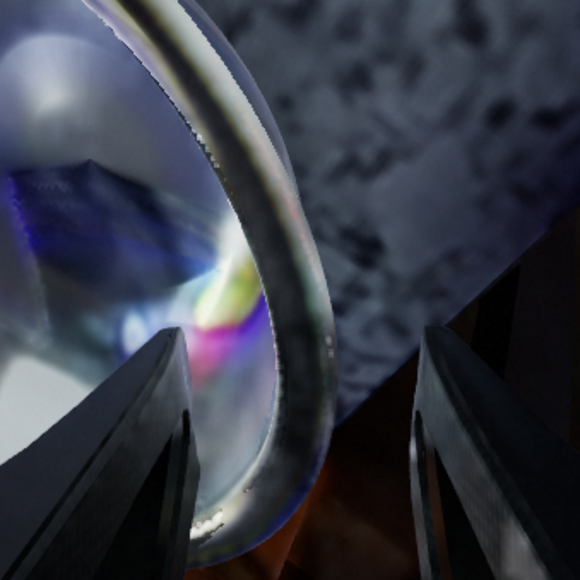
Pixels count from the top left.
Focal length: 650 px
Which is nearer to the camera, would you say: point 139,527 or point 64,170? point 139,527
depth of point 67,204 ~156 mm
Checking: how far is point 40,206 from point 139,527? ~97 mm
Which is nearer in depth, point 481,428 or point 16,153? point 481,428
